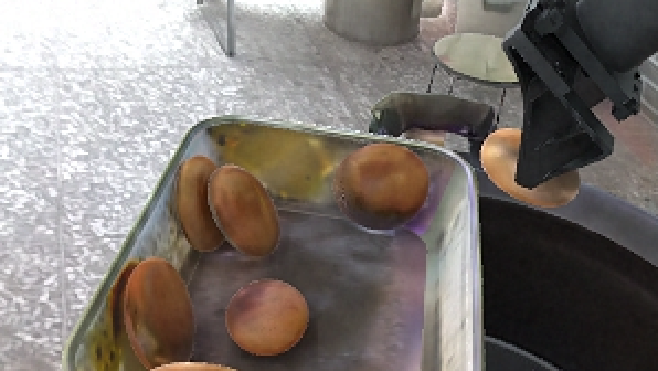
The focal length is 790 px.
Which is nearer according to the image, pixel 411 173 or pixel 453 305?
pixel 453 305

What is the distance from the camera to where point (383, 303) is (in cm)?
63.1

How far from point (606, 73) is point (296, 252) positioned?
0.304m

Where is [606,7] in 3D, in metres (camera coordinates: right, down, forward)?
(0.172, -0.110, 0.483)

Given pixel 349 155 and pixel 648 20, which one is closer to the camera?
pixel 648 20

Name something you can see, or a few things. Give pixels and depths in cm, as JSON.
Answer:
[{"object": "fried food", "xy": [263, 327], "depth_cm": 56.5}, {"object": "fried cake", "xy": [383, 182], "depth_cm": 69.1}]

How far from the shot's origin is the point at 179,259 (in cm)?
63.9

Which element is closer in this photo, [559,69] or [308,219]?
[559,69]

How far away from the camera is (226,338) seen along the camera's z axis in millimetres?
585

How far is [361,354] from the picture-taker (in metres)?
0.582

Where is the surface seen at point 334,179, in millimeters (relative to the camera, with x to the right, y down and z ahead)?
(5, -4, 702)

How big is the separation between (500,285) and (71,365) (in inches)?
20.91

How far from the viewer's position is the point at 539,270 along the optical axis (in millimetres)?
849

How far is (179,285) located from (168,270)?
0.045ft

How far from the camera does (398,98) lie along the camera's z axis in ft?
2.740

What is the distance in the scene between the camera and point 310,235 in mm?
698

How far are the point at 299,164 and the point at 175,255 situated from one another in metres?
0.148

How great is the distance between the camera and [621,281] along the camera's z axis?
0.799 metres
